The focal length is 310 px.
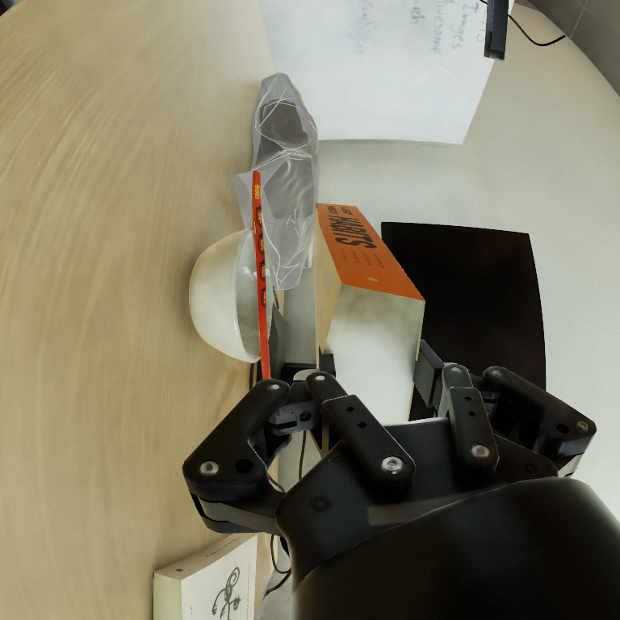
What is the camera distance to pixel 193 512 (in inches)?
9.81

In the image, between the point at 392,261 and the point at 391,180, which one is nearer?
the point at 392,261

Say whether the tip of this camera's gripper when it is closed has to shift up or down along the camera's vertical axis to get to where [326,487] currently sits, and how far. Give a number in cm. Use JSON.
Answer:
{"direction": "down", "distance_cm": 2.0}

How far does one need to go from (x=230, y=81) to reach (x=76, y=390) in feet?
1.348

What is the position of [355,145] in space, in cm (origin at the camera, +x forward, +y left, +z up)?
(90.0, -15.1, 54.2)

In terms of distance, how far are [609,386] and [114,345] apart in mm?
1204

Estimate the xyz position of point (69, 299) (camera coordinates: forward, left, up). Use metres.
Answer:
(0.131, 0.132, 0.006)

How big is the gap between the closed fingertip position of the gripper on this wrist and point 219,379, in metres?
0.237

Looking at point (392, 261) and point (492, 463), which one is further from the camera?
point (392, 261)

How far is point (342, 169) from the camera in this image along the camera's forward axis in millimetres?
880

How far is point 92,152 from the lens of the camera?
0.134 meters

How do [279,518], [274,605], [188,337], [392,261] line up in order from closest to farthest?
[279,518]
[392,261]
[188,337]
[274,605]

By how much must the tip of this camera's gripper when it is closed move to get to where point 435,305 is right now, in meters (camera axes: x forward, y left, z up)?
(0.369, -0.201, 0.034)

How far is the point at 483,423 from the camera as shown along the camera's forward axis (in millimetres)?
78

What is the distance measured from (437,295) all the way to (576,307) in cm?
60.9

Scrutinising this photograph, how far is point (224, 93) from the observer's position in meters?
0.317

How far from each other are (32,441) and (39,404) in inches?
0.79

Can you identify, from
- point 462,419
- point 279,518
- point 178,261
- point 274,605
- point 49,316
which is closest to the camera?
point 279,518

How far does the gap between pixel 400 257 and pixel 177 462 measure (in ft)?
1.646

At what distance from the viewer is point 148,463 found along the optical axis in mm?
193

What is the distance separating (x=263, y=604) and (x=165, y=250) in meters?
0.980

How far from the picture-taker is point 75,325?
5.34 inches

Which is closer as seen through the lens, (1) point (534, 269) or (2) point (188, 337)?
(2) point (188, 337)

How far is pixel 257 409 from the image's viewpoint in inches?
3.97

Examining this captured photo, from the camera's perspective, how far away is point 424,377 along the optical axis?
14.2cm

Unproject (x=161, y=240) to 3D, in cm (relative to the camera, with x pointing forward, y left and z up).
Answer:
(22.4, 12.2, 5.6)

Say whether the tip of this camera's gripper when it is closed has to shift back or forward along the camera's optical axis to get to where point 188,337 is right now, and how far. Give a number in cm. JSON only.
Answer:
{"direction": "forward", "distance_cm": 10.6}
